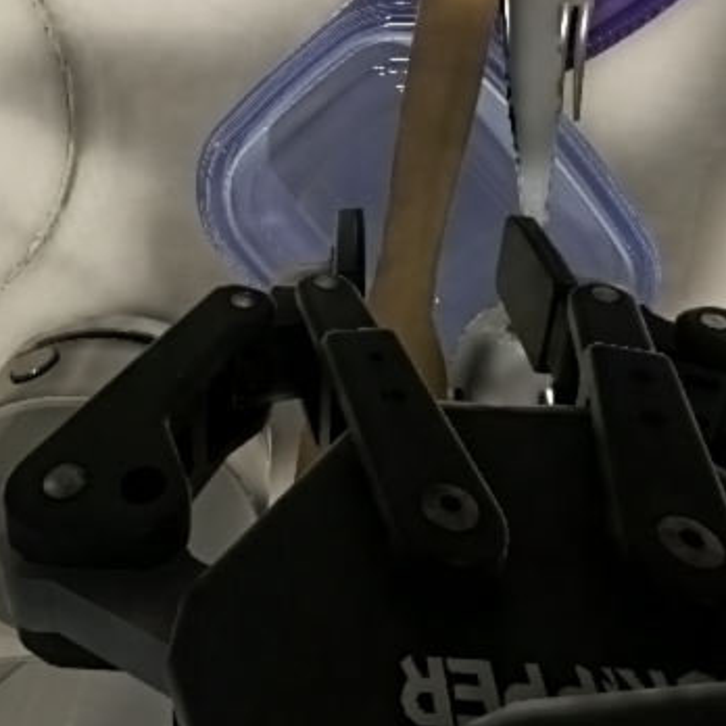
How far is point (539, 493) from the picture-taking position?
0.088 meters

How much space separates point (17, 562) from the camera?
0.080 meters

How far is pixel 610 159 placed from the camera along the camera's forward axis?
11.23 inches

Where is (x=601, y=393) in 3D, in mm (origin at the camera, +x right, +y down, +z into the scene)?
(31, 2, 96)

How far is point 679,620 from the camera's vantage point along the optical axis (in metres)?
0.075

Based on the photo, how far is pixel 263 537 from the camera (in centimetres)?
7.9

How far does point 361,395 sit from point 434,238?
0.132 metres

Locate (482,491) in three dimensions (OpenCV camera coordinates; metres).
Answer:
(0.012, 0.012, 0.077)

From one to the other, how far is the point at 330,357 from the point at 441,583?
0.036 meters

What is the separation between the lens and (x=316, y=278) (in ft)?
0.402

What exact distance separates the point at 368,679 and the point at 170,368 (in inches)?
2.01

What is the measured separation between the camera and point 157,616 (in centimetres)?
7.7

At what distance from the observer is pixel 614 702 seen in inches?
1.79

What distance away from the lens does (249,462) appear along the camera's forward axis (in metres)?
0.304

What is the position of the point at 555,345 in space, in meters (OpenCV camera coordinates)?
(0.037, -0.006, 0.138)
